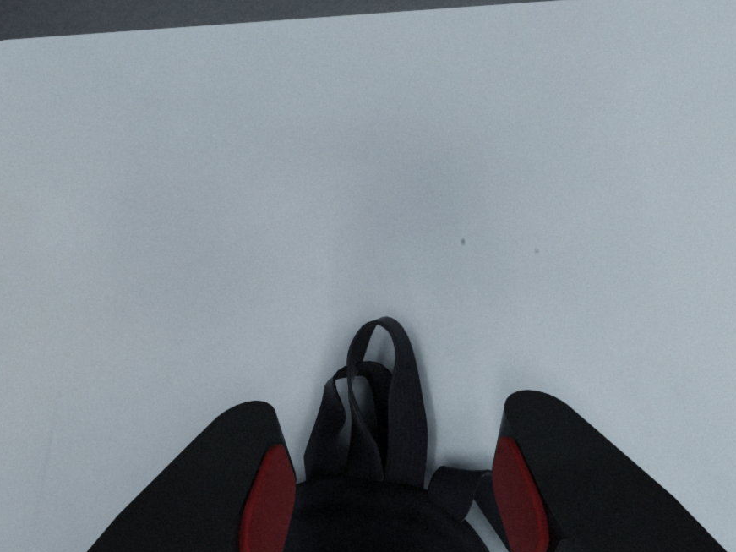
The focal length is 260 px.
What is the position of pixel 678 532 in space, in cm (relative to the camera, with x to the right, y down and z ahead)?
(7.5, 6.2, 5.2)

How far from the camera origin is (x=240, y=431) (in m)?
0.094

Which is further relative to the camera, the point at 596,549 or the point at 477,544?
the point at 477,544

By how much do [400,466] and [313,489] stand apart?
0.052m

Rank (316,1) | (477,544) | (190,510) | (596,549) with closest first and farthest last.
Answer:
(596,549)
(190,510)
(477,544)
(316,1)

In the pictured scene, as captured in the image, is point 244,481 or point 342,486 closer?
point 244,481

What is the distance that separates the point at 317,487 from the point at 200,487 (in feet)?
0.309

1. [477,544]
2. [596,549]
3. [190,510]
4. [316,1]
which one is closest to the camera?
[596,549]

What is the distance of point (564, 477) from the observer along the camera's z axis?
66mm

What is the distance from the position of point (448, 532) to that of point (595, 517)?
114mm

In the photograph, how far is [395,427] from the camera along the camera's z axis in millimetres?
151

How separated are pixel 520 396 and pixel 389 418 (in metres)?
0.085

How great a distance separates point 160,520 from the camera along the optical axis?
7.1cm

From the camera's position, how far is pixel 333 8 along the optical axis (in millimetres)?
1309

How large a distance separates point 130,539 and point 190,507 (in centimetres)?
1.3

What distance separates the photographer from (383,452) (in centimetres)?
17.1

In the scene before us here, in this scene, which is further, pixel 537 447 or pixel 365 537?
pixel 365 537

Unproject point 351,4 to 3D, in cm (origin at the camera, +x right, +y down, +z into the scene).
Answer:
(-5.2, -122.7, 130.3)

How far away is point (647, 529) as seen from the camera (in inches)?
2.10

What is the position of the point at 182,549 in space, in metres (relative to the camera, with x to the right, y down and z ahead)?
(-0.045, 0.068, 0.064)

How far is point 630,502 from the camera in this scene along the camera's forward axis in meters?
0.059

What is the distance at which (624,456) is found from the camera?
69 millimetres

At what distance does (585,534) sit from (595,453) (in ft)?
0.082
